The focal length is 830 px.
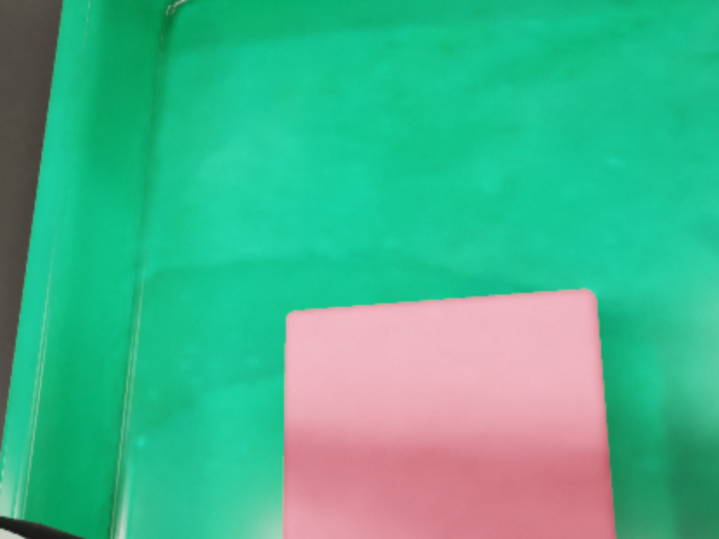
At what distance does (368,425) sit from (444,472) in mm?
16

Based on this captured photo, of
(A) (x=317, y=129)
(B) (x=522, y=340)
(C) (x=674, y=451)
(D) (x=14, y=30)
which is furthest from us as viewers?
(D) (x=14, y=30)

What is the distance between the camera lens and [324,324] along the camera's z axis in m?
0.158

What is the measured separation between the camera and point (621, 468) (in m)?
0.191

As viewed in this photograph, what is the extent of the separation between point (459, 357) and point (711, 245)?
86mm

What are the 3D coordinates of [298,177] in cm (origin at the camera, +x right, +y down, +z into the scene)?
(-1.7, -2.6, 23.5)

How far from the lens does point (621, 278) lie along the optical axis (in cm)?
20.2

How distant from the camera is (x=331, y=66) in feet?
0.792

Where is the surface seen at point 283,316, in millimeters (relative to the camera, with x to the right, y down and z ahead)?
(-21, 13, 226)

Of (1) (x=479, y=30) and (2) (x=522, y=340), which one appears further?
(1) (x=479, y=30)

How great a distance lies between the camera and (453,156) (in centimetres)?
22.3

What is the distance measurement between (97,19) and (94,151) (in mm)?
39

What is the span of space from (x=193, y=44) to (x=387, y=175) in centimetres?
7.9

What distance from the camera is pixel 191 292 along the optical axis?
0.236 metres

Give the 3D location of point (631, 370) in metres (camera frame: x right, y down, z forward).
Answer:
(0.065, 0.024, 0.196)

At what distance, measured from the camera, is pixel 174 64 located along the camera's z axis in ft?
0.845

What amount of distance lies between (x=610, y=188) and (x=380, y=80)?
72mm

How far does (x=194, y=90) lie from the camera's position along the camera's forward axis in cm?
25.3

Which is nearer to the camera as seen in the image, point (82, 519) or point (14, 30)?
point (82, 519)

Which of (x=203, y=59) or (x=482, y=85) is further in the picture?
(x=203, y=59)

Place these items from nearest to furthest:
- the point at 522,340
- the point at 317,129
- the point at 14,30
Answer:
the point at 522,340 → the point at 317,129 → the point at 14,30

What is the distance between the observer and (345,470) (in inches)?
5.90

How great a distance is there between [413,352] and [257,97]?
122 millimetres
